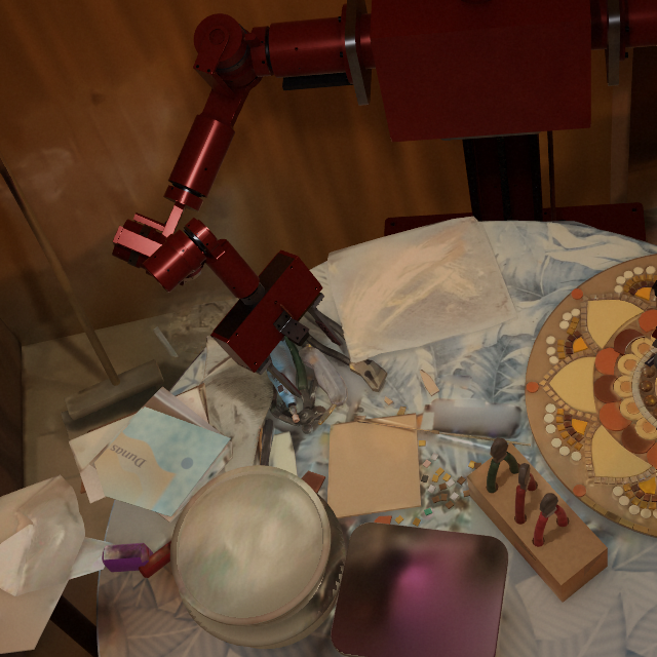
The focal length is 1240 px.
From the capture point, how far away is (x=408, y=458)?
190.6cm

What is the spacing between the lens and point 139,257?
1904 millimetres

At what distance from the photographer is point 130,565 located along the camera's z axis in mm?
1875

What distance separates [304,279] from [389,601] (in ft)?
1.530

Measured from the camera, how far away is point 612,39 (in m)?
1.721

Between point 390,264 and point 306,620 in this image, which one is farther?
point 390,264

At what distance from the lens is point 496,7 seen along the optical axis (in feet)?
5.639

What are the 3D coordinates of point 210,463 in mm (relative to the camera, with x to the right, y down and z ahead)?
(-181, 208, 1911)

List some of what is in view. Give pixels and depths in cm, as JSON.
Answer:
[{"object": "whitish rectangular sheet", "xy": [391, 306], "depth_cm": 205.6}, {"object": "large round tub", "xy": [287, 576], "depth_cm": 169.8}, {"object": "book", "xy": [169, 408], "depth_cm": 198.3}, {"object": "purple block", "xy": [118, 557], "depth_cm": 186.9}, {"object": "booklet", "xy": [166, 472], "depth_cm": 191.8}, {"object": "pliers", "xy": [527, 480], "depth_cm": 168.2}]

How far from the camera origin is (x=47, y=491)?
1986 mm

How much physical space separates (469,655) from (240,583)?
325mm

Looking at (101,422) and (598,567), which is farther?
(101,422)

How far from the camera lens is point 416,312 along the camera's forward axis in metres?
2.042

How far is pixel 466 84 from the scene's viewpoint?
1.800 metres

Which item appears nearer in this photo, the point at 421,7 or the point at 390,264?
the point at 421,7

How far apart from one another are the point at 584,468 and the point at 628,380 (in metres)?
0.162

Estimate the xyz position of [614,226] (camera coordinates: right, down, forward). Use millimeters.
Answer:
(615, -220, 2670)

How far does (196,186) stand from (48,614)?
2.261 feet
